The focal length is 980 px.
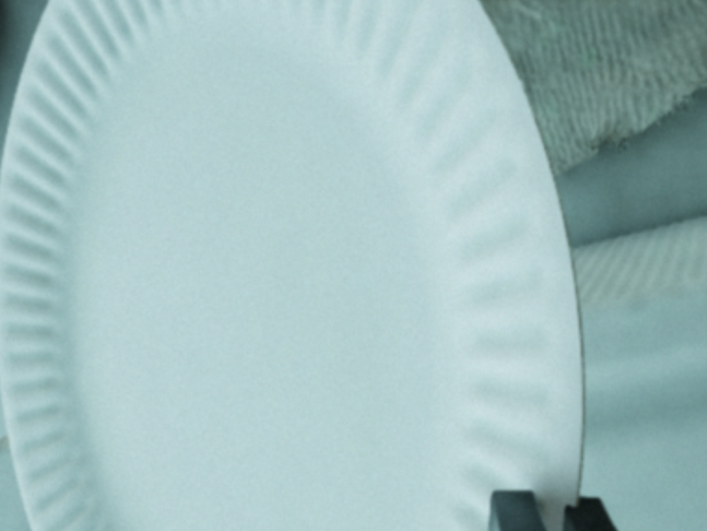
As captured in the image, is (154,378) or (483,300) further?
(154,378)

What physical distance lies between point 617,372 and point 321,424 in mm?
125

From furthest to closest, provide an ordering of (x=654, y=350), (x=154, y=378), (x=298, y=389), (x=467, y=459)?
(x=654, y=350)
(x=154, y=378)
(x=298, y=389)
(x=467, y=459)

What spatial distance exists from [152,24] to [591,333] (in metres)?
0.157

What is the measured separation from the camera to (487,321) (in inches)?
6.83

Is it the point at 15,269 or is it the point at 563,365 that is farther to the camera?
the point at 15,269

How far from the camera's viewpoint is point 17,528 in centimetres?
38.3

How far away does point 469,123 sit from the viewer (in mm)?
174

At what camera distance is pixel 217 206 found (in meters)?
0.244

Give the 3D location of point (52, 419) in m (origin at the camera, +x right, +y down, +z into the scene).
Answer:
(-0.093, 0.048, 0.307)

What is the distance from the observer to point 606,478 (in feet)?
1.017

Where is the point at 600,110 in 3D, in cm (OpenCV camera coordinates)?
(10.6, -6.7, 42.1)

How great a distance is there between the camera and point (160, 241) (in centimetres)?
26.4

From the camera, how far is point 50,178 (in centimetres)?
30.0

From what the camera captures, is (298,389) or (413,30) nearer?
(413,30)

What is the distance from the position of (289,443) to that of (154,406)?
0.059m

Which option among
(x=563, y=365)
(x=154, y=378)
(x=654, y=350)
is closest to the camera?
(x=563, y=365)

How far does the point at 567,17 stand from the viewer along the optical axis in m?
0.431

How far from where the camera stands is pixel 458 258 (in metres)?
0.182

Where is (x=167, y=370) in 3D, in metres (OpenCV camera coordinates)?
(-0.050, 0.028, 0.264)

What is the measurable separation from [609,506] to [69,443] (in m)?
0.172

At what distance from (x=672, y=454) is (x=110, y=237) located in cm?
18.4

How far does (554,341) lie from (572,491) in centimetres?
2.5
